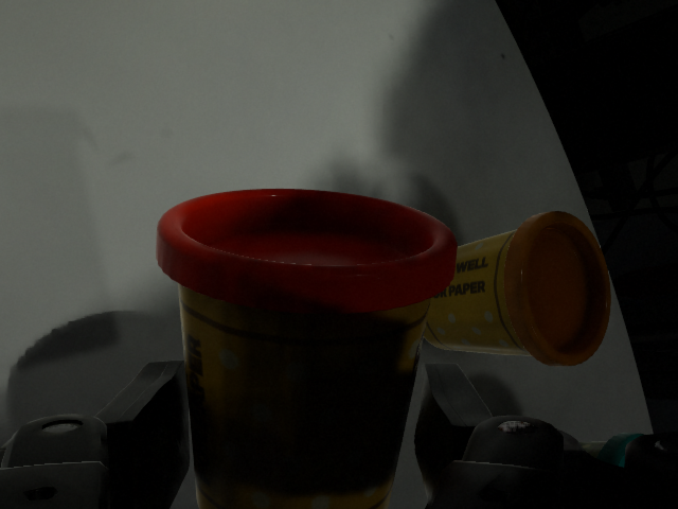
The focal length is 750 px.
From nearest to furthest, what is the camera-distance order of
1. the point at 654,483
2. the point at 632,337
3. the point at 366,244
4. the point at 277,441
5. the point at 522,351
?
1. the point at 654,483
2. the point at 277,441
3. the point at 366,244
4. the point at 522,351
5. the point at 632,337

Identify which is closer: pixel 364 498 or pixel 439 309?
pixel 364 498

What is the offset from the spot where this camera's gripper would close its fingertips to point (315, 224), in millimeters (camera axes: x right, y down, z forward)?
(2, -36, 6)

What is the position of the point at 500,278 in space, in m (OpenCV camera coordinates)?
(0.052, 0.008, 0.238)

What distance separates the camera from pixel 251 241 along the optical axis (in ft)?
0.460

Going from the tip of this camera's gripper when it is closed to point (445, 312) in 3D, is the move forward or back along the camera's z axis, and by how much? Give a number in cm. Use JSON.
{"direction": "forward", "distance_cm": 11.4}

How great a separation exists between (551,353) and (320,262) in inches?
5.02

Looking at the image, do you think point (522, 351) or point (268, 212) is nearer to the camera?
point (268, 212)

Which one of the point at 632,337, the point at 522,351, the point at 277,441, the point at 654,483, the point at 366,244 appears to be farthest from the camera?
the point at 632,337

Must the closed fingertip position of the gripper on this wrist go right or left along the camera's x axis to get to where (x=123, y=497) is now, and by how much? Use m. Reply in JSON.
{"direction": "left", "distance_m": 0.024}

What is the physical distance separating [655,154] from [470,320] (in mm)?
278

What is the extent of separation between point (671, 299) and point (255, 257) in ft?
2.546

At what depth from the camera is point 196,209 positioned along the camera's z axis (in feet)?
0.444

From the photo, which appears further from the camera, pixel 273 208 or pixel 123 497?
pixel 273 208

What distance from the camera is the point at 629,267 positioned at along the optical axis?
97.2 cm

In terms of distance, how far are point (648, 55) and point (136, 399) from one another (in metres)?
0.417

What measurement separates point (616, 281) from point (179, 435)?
43.2cm

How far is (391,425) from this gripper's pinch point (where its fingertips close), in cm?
2.4

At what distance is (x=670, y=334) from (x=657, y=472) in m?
0.340

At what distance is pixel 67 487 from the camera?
0.230 ft

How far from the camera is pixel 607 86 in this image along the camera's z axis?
470mm

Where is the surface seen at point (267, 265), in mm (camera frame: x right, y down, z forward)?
(-10, 2, 106)

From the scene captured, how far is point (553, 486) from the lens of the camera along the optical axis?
0.071 meters

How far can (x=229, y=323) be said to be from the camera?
0.374 feet

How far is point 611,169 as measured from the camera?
5.008 ft

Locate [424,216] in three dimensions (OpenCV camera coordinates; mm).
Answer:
(16, -7, 138)

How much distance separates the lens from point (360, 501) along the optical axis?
0.424 ft
